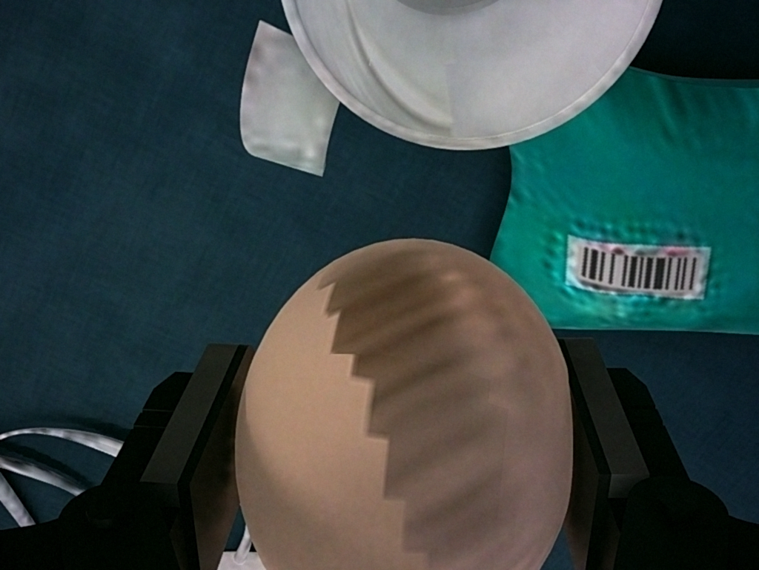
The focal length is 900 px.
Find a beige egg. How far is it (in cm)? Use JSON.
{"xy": [375, 470], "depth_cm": 11.5}
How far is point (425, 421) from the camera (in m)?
0.116
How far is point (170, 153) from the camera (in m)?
0.304
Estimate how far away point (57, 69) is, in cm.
29.2
